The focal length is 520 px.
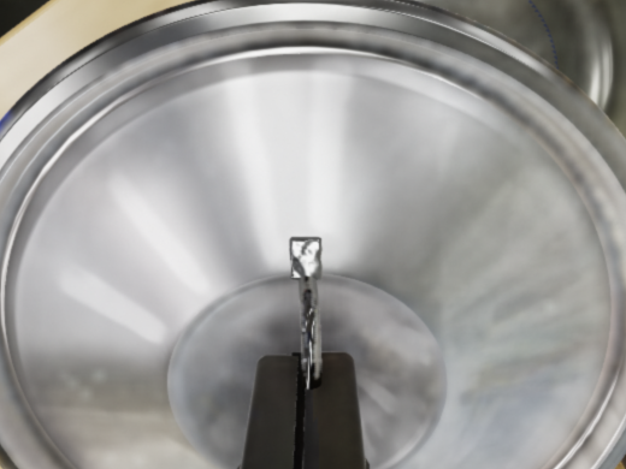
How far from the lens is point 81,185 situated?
79 mm

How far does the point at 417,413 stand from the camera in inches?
3.56

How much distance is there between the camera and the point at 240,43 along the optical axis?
0.234 feet

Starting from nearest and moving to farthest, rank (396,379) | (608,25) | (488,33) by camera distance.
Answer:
(488,33), (396,379), (608,25)

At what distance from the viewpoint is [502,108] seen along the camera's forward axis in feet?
0.247

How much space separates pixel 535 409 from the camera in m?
0.094

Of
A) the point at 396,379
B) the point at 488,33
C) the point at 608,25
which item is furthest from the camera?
the point at 608,25

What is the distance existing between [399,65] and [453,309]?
38mm

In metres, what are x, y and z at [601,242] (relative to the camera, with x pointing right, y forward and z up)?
(0.046, 0.084, -0.001)

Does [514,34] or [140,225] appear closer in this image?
[140,225]

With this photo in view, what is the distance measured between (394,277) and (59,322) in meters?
0.055

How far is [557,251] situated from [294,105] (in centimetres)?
4.7

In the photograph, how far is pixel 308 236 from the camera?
0.076m

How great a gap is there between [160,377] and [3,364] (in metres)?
0.032

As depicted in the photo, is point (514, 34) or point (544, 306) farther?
point (514, 34)

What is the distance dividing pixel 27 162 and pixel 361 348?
6.1cm

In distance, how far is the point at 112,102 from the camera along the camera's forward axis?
75mm

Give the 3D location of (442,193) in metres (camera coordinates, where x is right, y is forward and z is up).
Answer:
(0.019, 0.076, 0.006)

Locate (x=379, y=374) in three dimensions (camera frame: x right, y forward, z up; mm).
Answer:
(12, 93, -25)

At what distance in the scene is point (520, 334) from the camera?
0.281 feet

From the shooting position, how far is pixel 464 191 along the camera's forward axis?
0.077m

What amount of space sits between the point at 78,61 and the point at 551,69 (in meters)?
0.062

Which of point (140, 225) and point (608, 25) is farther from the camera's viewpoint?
point (608, 25)
